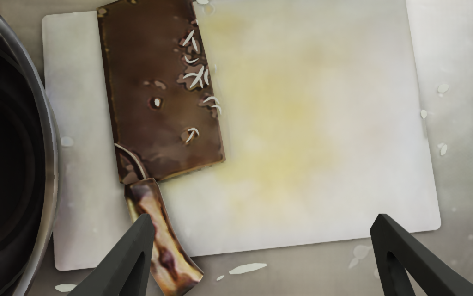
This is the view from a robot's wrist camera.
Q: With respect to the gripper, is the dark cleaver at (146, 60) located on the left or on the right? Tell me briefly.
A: My answer: left.
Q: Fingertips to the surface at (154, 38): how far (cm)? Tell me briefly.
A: 25.9 centimetres away.
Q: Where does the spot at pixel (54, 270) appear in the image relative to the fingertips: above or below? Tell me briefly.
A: In the image, the spot at pixel (54, 270) is below the fingertips.
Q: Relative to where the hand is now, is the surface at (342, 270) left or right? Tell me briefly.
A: The surface at (342, 270)? right.
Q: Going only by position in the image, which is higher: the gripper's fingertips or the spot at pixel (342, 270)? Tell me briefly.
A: The gripper's fingertips are higher in the image.
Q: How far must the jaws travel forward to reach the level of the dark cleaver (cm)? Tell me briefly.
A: 22.0 centimetres.
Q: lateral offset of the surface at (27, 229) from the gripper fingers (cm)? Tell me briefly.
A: About 22.9 centimetres to the left, I think.
